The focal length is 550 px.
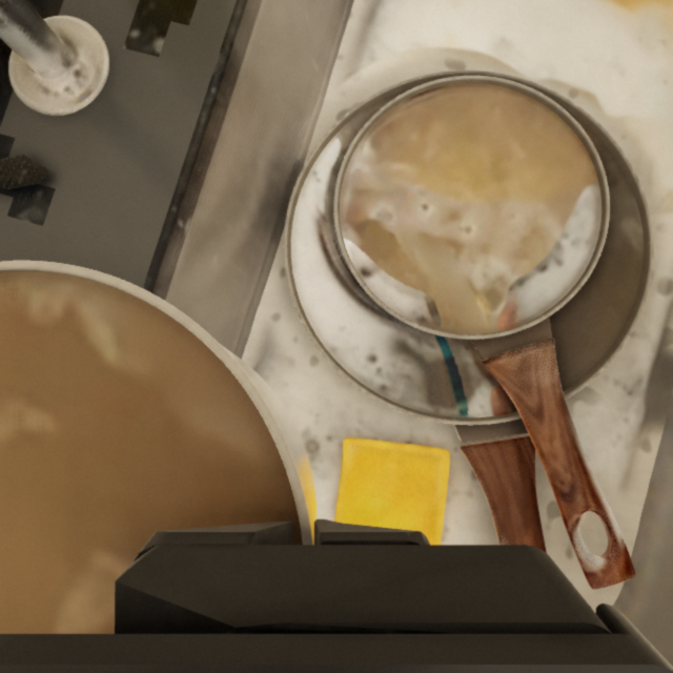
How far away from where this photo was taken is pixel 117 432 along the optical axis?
0.494 ft

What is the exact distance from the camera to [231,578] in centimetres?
8.5

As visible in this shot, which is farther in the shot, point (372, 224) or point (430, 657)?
point (372, 224)

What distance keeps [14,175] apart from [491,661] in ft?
0.967

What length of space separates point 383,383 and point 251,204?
153mm

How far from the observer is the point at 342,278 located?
0.396 m

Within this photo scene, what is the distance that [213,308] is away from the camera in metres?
0.355

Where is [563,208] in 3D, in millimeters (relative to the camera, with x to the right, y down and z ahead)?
(158, -89, 380)

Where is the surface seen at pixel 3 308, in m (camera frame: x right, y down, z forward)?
(-0.096, -0.008, 0.157)

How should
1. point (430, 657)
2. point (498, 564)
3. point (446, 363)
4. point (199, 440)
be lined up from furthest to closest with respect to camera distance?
point (446, 363)
point (199, 440)
point (498, 564)
point (430, 657)

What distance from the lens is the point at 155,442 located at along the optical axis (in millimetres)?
149

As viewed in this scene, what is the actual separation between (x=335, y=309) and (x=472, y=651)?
1.093ft

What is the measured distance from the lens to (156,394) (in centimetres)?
15.1

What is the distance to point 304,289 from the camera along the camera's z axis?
0.397 metres

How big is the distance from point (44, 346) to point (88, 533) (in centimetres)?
5.4

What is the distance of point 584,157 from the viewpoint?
0.382m

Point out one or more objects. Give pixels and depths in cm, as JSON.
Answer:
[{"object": "chrome tap spout", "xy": [39, 53], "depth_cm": 25.3}, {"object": "saucepan", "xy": [477, 199], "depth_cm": 38.5}]

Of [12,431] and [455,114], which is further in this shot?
[455,114]
